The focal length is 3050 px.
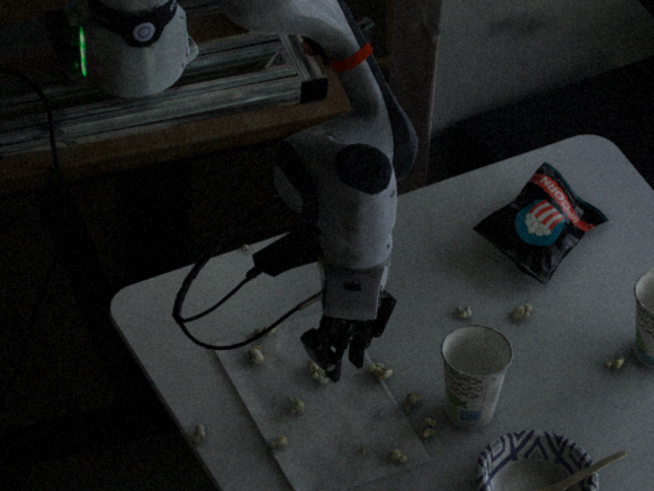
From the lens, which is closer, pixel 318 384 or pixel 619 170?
pixel 318 384

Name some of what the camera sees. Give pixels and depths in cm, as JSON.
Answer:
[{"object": "long cord", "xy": [55, 155], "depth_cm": 411.9}, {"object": "black popcorn bag", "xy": [529, 242], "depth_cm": 399.5}]

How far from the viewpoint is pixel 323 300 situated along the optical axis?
3619 mm

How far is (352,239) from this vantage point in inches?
141.17

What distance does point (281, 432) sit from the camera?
3.797 metres

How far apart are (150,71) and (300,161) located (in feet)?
1.928

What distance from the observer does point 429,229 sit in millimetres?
4060

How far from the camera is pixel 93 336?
4.756m

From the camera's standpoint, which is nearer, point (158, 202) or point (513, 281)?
point (513, 281)

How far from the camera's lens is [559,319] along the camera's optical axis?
3958 millimetres

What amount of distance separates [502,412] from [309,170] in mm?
451

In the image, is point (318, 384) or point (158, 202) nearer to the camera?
point (318, 384)

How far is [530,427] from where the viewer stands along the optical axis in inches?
150.63

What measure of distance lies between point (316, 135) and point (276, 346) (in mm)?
374

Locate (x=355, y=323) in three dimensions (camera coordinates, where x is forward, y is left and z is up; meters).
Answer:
(3.739, -0.035, -0.095)

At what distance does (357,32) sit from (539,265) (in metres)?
0.499

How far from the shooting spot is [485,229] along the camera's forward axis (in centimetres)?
400.0

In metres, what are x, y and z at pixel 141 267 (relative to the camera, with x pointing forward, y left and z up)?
(4.350, 0.264, -0.031)
